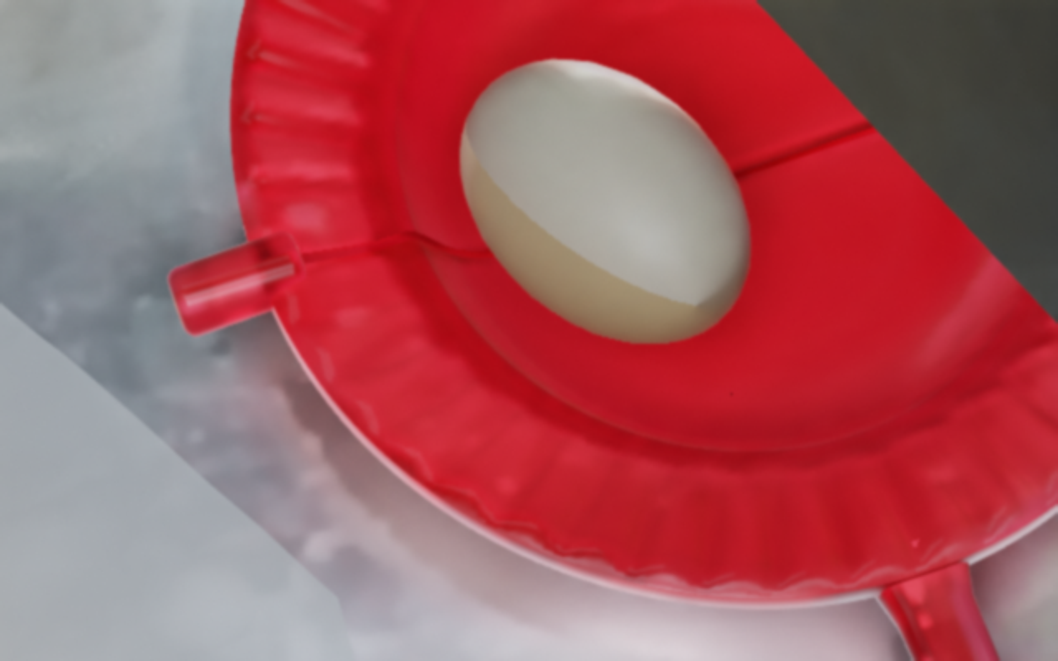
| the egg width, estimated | 5 centimeters |
